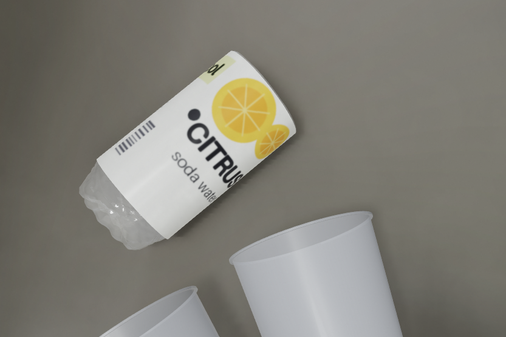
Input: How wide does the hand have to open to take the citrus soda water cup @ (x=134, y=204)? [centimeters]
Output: 5.8cm
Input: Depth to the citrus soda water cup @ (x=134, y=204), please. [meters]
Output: 0.329m
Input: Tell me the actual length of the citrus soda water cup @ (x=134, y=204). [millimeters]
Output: 118mm
